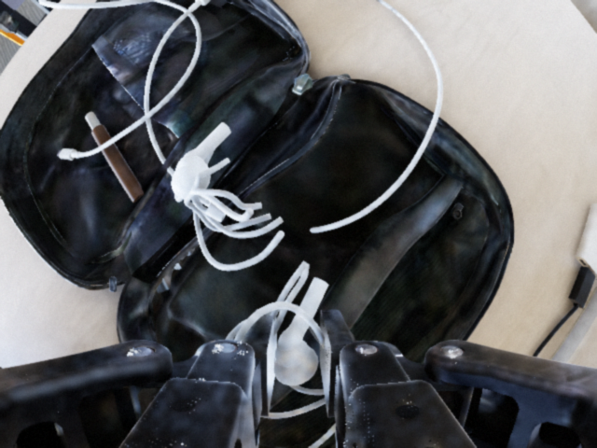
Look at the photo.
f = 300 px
Operator: How far do I shift left or right to line up with the black cable at column 582, row 277? Tell me briefly.
Robot: Approximately 23 cm right.
Operator: From the wrist camera view, is the slim brown stick at column 113, row 151 on the gripper's left side? Answer yes or no.
Robot: yes
Operator: How far across, left or right, is the white charging cable at column 66, row 154 from the jaws? Tell me briefly.
Robot: I'd say 15 cm left.
Operator: The slim brown stick at column 113, row 151: does the gripper go up or down in its camera picture to point straight at it? Tell me briefly.
Robot: Shift up, then it points at the slim brown stick at column 113, row 151.
